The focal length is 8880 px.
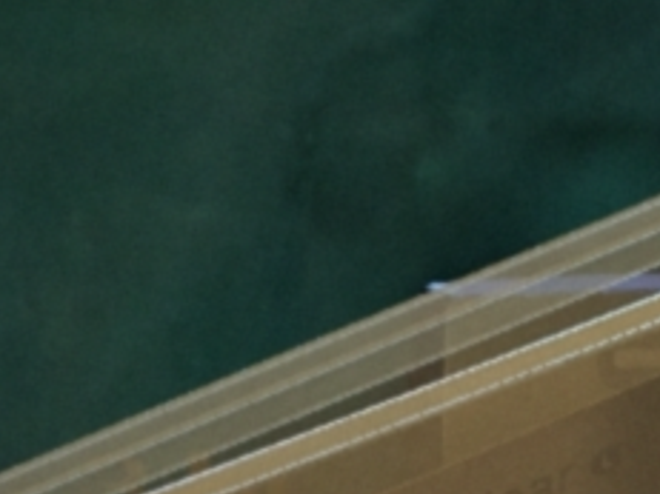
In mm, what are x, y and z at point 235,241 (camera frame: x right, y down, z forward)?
(-24, -1, 2229)

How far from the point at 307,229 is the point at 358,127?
30 millimetres

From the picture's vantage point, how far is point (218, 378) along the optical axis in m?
2.226

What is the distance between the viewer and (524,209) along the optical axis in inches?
89.97

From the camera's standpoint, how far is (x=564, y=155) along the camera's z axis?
228.9 cm

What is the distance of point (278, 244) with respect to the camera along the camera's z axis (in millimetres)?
2234

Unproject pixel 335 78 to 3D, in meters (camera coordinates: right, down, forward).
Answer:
(0.001, -0.043, 2.243)

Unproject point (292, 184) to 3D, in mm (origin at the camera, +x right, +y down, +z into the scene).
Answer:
(-9, -16, 2236)

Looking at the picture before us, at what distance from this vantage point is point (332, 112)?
2242 mm

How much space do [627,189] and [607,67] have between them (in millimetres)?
34

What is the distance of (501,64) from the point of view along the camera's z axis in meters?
2.272

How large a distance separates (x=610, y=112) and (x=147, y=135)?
0.134 meters

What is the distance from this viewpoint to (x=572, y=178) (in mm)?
2292

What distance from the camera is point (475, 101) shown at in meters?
2.269

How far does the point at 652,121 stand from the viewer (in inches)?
90.79
